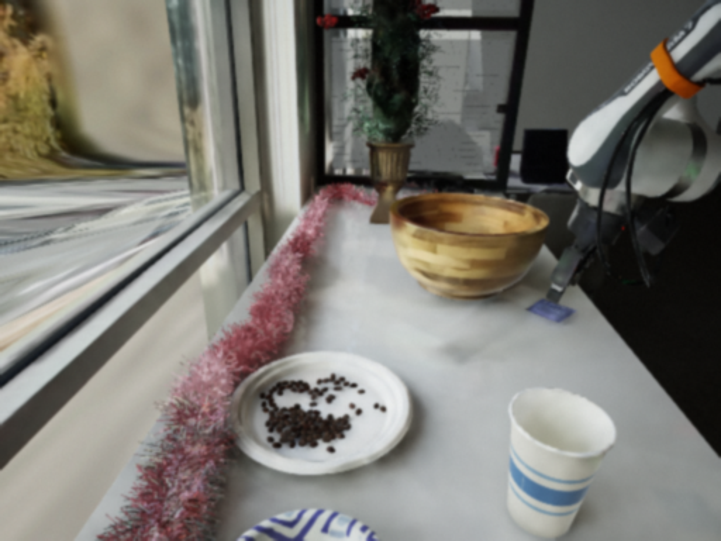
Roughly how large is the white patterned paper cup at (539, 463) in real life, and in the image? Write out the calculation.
Actual size ≈ 13.4 cm
Edge pixels: (511, 516), (578, 394)
Size in pixels = √((578 - 511)² + (516 - 394)²) = 139 px
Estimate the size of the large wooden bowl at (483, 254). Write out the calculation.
Actual size ≈ 25.9 cm
Edge pixels: (394, 246), (542, 246)
Size in pixels = 542 - 394 = 148 px
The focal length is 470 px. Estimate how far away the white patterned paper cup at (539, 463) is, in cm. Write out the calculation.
Distance from the camera = focal length · actual size / size in pixels = 470 · 13.4 / 139 = 45.3 cm
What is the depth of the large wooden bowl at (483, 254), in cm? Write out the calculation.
Distance from the camera = focal length · actual size / size in pixels = 470 · 25.9 / 148 = 82.2 cm
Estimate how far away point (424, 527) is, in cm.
44.4
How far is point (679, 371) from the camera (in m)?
2.105
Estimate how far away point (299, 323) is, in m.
0.792
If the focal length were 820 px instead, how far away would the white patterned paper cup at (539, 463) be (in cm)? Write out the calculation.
Distance from the camera = focal length · actual size / size in pixels = 820 · 13.4 / 139 = 79.1 cm
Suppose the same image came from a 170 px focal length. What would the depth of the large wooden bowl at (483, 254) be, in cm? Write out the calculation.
Distance from the camera = focal length · actual size / size in pixels = 170 · 25.9 / 148 = 29.8 cm
